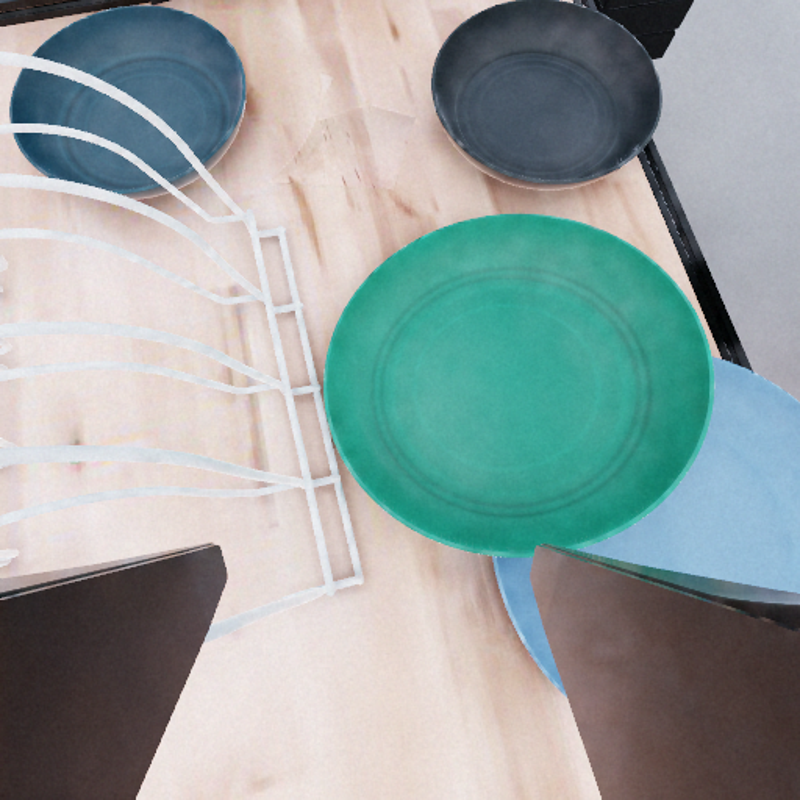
1. Along the direction of approach, how far does the white wire dish rack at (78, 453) lie ahead of the tips?
4.1 cm.
2. how far r the fingers from the green plate at (527, 377)
25.9 cm.
3. I want to know the distance between the gripper fingertips and the spot at (757, 513).
34.9 cm.
